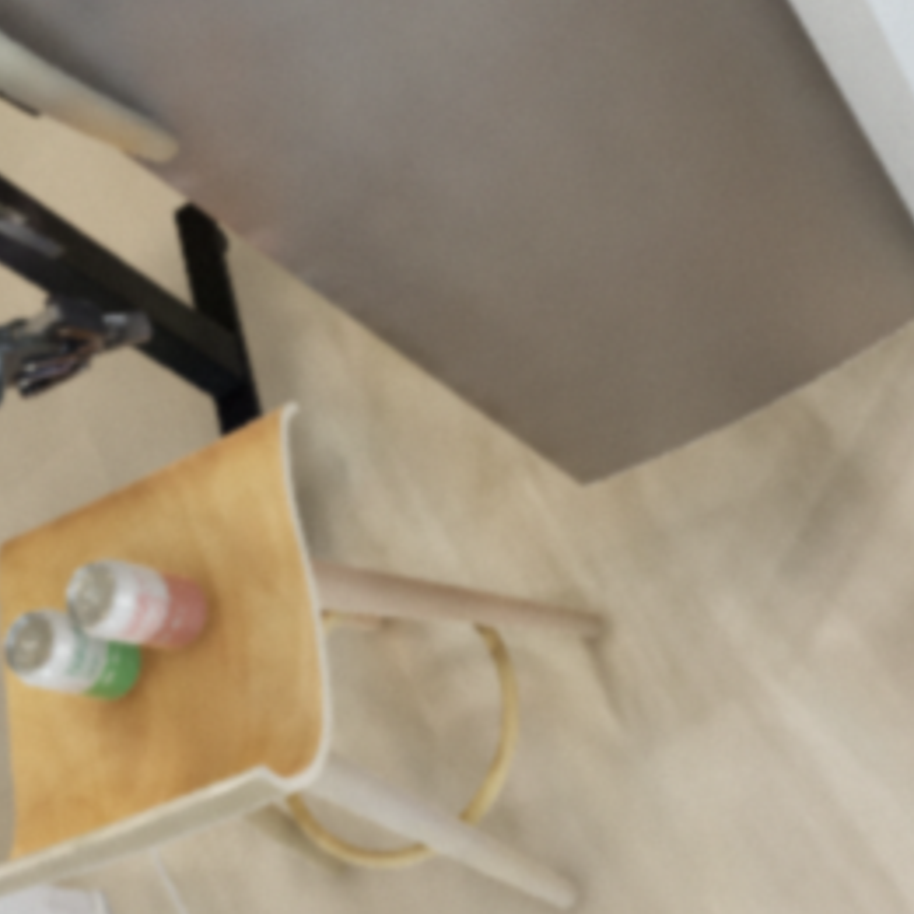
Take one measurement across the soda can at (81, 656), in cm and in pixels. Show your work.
Real size ≈ 12.3 cm
Edge pixels: (7, 638), (139, 671)
Size in pixels = √((139 - 7)² + (671 - 638)²) = 136 px
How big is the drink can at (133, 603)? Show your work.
Real size ≈ 12.4 cm
Edge pixels: (66, 593), (206, 614)
Size in pixels = √((206 - 66)² + (614 - 593)²) = 142 px
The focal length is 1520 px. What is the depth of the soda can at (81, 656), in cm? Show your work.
Distance = focal length · real size / size in pixels = 1520 · 12.3 / 136 = 137.5 cm
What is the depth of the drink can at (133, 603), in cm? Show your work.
Distance = focal length · real size / size in pixels = 1520 · 12.4 / 142 = 132.7 cm
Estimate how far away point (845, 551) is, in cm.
165.7
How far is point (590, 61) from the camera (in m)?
1.161
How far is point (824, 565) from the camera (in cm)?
166.4
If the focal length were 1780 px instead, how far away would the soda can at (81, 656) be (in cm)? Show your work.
Distance = focal length · real size / size in pixels = 1780 · 12.3 / 136 = 161.0 cm
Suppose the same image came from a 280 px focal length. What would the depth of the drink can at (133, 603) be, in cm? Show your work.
Distance = focal length · real size / size in pixels = 280 · 12.4 / 142 = 24.5 cm
